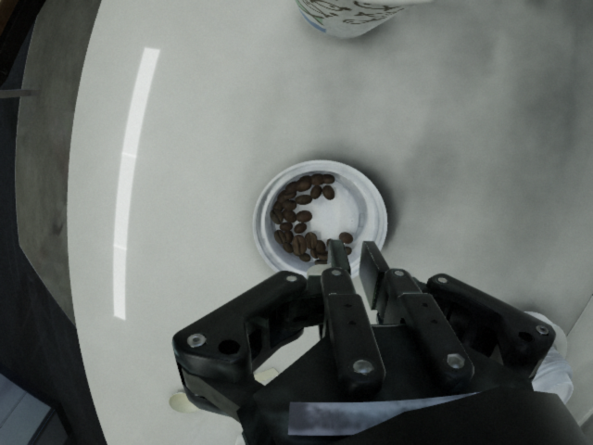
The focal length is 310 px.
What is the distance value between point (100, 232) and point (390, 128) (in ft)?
0.835

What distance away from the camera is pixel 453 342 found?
2.91 inches

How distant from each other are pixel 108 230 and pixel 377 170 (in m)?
0.228

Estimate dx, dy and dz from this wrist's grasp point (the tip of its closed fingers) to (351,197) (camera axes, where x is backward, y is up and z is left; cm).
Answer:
(-5.1, 3.6, -0.9)

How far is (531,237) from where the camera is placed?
0.749ft

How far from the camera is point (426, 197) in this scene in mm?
219

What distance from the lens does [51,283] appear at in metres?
1.294

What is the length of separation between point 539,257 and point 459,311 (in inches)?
8.20

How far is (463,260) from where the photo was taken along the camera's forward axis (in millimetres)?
237

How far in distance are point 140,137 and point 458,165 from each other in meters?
0.243

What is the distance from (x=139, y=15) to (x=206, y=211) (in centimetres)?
16.6

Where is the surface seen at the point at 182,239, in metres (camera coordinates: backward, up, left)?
(-0.236, -0.014, 0.092)

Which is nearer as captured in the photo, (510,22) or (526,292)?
(510,22)

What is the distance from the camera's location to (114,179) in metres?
0.220

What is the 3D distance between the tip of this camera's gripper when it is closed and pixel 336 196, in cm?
6.1

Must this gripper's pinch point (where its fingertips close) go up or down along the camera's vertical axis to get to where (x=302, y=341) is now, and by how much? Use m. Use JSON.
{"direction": "down", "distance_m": 0.091}

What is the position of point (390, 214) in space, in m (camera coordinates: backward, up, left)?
(-0.225, 0.006, -0.071)

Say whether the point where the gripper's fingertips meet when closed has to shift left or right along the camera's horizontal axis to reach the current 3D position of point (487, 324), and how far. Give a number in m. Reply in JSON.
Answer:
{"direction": "right", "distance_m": 0.041}

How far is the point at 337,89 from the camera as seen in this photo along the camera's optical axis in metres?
0.195

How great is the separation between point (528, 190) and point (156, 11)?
334 mm

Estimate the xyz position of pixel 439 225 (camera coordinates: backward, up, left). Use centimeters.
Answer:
(-22.7, -0.3, -11.4)

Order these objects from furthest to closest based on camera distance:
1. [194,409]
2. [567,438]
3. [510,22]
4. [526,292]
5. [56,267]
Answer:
[56,267], [194,409], [526,292], [510,22], [567,438]

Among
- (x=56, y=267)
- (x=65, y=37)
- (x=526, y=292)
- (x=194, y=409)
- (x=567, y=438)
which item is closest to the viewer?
(x=567, y=438)

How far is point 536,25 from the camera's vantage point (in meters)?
0.164

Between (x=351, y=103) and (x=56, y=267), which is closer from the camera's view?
(x=351, y=103)

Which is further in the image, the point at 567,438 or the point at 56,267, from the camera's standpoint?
the point at 56,267

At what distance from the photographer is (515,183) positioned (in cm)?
21.2
